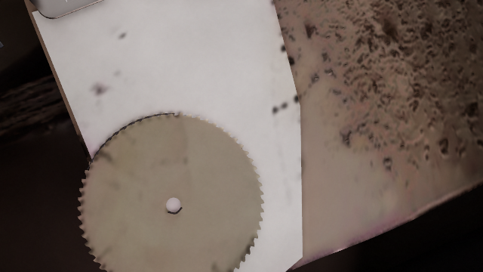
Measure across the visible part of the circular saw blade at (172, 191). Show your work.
Actual size ≈ 29.5 cm
Opposite edges: (80, 191), (263, 191)
Size in the image = 263 - 80 = 183 px
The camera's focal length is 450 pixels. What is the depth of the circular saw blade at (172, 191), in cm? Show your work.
Depth = focal length × actual size / size in the image = 450 × 29.5 / 183 = 72.5 cm
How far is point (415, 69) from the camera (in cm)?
82.4
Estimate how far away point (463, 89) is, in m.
0.84
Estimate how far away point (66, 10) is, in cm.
71.3
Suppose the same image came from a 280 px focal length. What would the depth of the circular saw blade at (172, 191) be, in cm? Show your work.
Depth = focal length × actual size / size in the image = 280 × 29.5 / 183 = 45.1 cm
